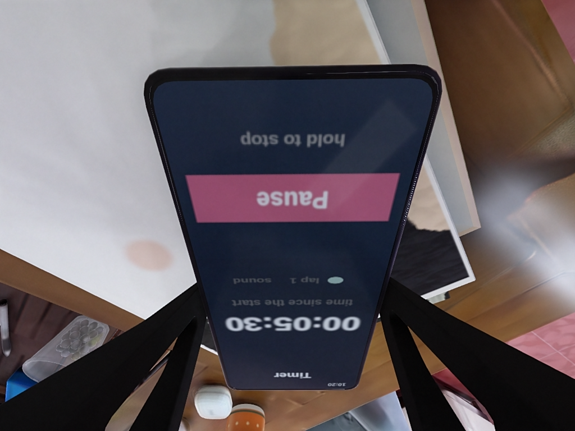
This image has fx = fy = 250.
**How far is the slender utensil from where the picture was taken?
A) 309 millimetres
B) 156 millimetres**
A

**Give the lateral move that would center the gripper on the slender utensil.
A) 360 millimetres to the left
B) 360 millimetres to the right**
A

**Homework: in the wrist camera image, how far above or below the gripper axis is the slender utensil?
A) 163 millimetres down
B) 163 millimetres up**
A

